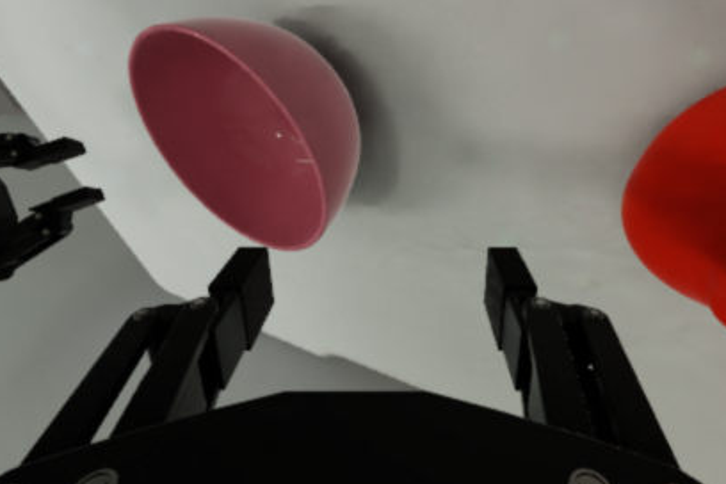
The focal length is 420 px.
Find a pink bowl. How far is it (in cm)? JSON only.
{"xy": [235, 137], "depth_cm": 30.7}
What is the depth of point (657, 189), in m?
0.146
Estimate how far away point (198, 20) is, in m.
0.201
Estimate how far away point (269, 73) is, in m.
0.190
